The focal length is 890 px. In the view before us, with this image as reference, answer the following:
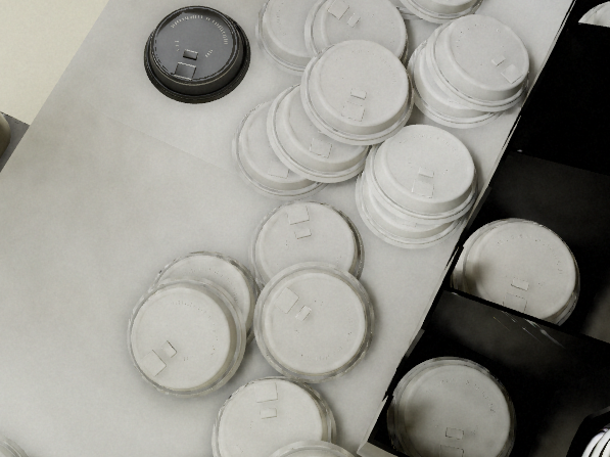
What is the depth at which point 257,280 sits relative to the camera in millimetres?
639

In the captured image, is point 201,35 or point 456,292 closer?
point 456,292

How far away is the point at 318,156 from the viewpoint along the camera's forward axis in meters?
0.635

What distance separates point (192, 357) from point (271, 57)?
0.806ft

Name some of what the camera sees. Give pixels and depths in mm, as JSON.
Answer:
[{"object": "white lid", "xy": [332, 239], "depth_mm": 633}, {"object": "black lid", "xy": [175, 60], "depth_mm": 675}]

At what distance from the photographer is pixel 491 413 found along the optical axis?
0.582 metres

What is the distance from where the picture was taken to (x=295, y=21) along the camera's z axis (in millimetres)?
687

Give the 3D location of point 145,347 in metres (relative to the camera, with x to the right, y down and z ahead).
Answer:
(-0.109, 0.081, 0.601)

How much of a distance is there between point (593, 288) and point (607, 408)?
0.583 ft

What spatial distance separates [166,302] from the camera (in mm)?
601

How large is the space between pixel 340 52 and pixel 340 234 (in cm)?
13.2

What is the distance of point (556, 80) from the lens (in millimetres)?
651

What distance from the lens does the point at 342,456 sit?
570mm

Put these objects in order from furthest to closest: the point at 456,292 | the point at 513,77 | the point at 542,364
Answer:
1. the point at 513,77
2. the point at 542,364
3. the point at 456,292

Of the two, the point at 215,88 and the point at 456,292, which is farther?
the point at 215,88

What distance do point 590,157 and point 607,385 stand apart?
0.230 m

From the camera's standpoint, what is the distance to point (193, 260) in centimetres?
62.6

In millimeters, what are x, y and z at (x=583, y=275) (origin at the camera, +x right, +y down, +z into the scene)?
(199, 33, 640)
